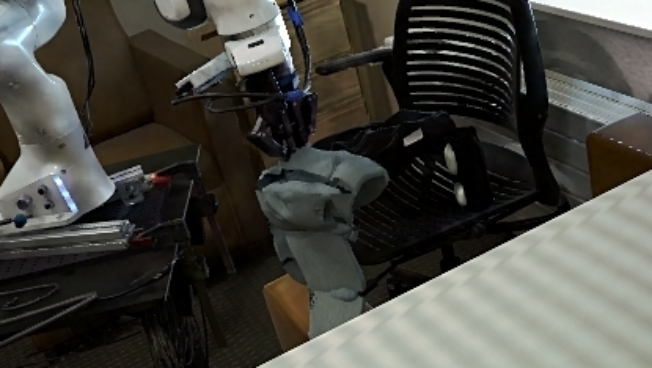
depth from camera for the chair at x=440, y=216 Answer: 2.06 meters
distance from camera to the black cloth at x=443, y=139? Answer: 1.91 meters
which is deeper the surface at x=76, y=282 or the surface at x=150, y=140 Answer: the surface at x=150, y=140
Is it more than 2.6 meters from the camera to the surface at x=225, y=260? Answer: no
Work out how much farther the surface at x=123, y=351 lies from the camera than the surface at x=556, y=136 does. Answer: 0.63 meters
